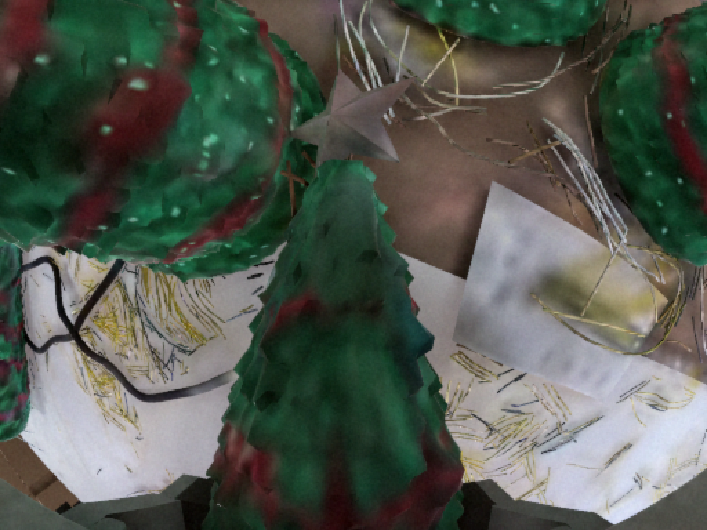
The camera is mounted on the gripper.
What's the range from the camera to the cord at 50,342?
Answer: Depth: 6.2 inches.
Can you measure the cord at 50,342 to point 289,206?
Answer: Roughly 8.3 inches in a straight line.
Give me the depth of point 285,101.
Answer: 3.2 inches, roughly.
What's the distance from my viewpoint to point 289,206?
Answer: Maybe 4.1 inches.
